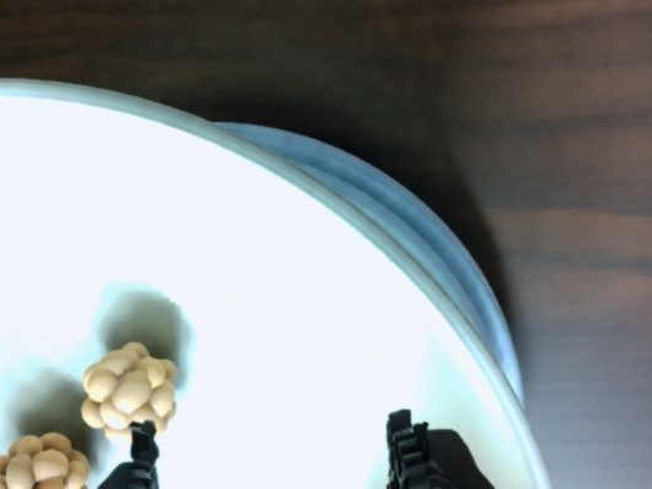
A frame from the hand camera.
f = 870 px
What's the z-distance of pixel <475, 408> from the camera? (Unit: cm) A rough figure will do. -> 16
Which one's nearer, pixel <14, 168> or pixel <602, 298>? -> pixel <14, 168>
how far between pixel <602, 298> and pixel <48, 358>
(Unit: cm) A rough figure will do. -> 14
